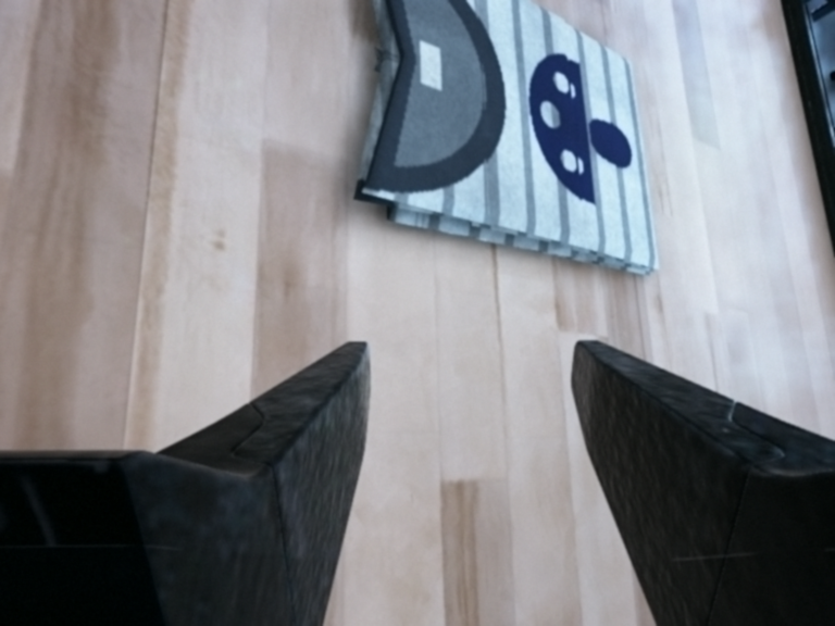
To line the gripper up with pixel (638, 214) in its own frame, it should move 130 millimeters right and 28 millimeters down.
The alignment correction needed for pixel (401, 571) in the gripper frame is 19 millimeters left and 144 millimeters down.
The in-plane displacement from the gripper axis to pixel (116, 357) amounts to 120 millimeters left and 39 millimeters down.
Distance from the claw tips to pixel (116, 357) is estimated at 149 millimeters.
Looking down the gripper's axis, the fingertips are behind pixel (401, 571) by 82 millimeters.
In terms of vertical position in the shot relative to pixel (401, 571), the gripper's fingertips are further up.
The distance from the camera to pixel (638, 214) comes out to 363 millimeters.
